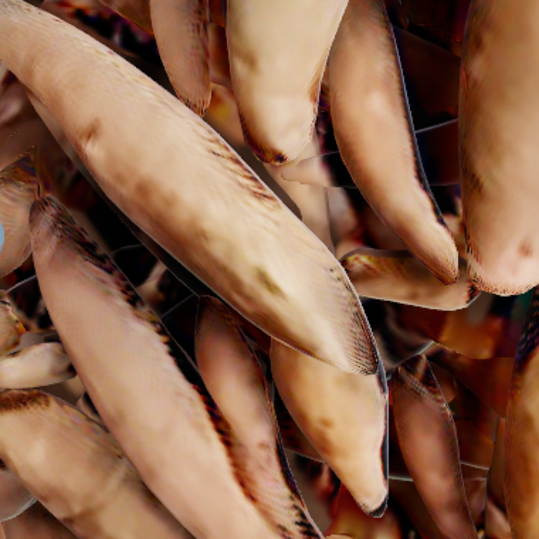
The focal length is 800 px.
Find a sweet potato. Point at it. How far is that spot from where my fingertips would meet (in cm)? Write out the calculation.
Where the fingertips would meet: at (297, 137), depth ≈ 11.3 cm
Sweet potato: at (362, 107), depth ≈ 17.4 cm
Ahead = object depth - fingertip depth = 17.4 - 11.3 = 6.1 cm
Right of the fingertips ≈ 1.5 cm
Down from the fingertips ≈ -1.7 cm
Straight-line distance = √(ahead² + right² + down²) = √(6.1² + 1.5² + (-1.7)²) = 6.5 cm
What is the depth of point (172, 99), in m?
0.175
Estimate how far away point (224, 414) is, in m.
0.202
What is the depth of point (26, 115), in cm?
25.2
